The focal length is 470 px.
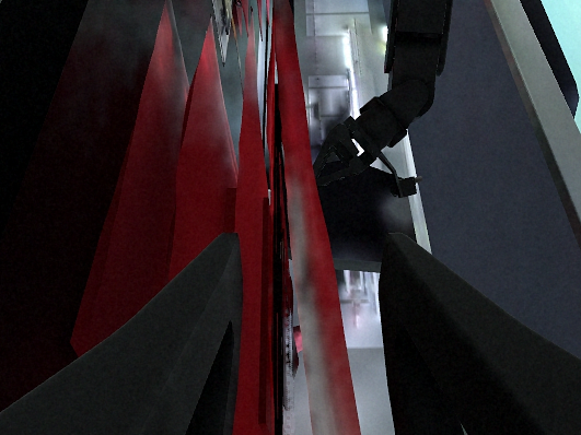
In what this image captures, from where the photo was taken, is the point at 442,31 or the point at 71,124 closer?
the point at 71,124

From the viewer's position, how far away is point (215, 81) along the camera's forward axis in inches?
8.93

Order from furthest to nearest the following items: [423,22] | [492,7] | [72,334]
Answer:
1. [492,7]
2. [423,22]
3. [72,334]

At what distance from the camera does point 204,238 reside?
0.632ft

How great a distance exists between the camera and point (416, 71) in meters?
0.617

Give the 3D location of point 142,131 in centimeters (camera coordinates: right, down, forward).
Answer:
(-6.0, -3.5, 19.0)

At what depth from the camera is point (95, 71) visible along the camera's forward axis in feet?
0.611

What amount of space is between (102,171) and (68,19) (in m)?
0.058

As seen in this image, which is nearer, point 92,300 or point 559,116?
point 92,300

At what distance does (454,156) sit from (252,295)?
0.980 m

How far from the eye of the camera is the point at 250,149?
0.639 ft

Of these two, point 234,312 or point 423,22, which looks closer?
point 234,312

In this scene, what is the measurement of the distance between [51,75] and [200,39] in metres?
0.251

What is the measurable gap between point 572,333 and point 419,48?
0.429 meters

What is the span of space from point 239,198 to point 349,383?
10.2 cm

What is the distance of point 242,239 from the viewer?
16.4 centimetres

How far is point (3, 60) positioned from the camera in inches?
6.48

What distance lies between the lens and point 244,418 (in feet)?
0.490

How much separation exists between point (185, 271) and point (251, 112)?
153 millimetres

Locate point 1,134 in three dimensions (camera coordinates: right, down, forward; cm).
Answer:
(-9.0, -2.6, 14.6)

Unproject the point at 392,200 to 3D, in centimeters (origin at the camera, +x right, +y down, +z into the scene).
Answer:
(29.4, -4.9, 134.4)

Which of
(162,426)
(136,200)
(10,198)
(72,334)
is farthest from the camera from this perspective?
(136,200)

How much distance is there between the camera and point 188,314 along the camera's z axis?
4.9 cm
